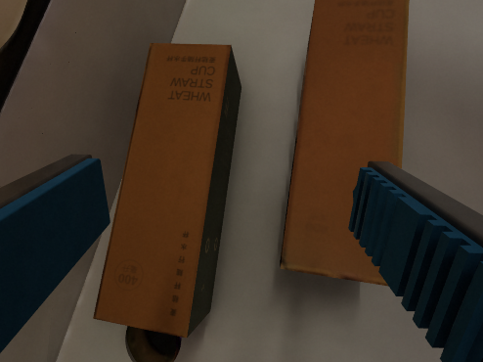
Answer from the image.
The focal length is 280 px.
Is the spot at (370, 36) less than 35 cm away from the gripper tips or not? True or false?
Answer: true
Is the target, the spot at (326, 100), left or right of where the fingers are?
Answer: right
How far back from the lens is the spot at (326, 100)? In cm, please.
Answer: ~19.2 cm
If I want the jaws centered on the spot at (326, 100) vertically in the wrist view, how far up or down do I go? In cm, please.
Answer: up by 1.6 cm
The spot at (112, 280): how do the jaws need to move on all three axes to get there? In cm, please.
Answer: left by 8.2 cm, down by 9.7 cm and forward by 7.4 cm
